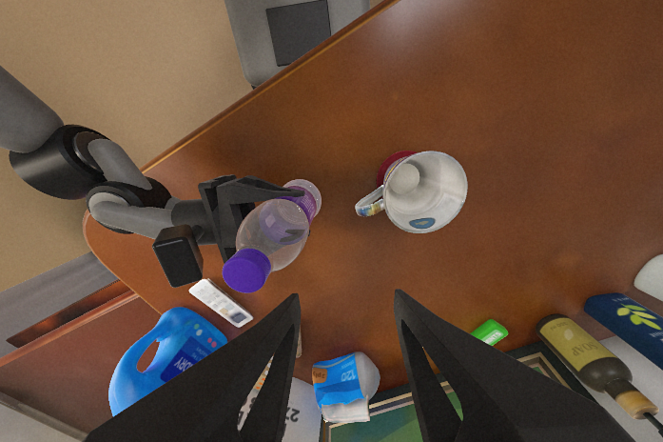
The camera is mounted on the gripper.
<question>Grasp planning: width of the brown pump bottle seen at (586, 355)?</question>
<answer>7.4 centimeters</answer>
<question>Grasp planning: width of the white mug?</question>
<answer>9.6 centimeters</answer>
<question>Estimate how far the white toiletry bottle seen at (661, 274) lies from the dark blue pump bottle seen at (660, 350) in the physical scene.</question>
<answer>13.9 centimeters</answer>
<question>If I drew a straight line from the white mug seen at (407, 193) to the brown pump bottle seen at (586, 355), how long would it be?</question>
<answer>42.9 centimeters</answer>
